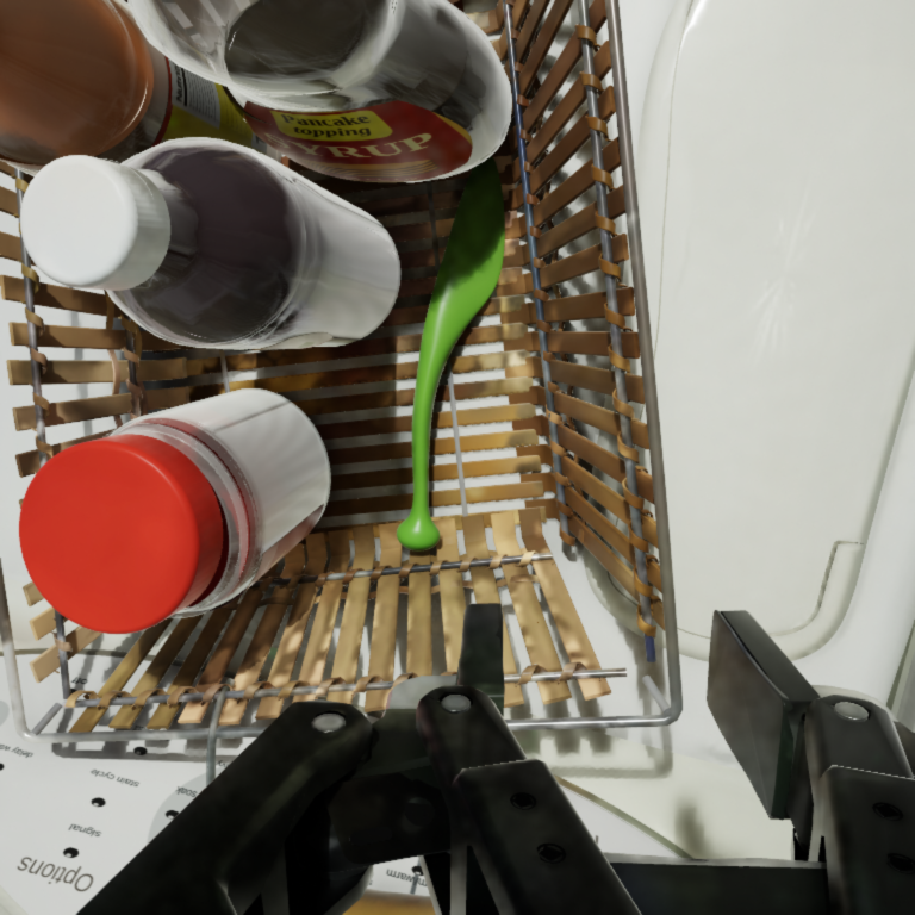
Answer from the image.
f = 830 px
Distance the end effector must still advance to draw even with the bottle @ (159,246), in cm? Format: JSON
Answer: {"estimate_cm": 4.9}
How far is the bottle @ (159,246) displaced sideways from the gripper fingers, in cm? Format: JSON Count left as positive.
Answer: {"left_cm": 10.3}
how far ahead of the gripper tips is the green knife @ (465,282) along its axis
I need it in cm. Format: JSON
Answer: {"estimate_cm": 20.7}
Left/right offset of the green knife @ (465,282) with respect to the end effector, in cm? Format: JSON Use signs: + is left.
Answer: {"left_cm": 3.2}
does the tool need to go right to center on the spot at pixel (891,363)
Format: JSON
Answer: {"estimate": true}
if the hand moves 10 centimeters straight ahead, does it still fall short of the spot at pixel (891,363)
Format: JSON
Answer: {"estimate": true}
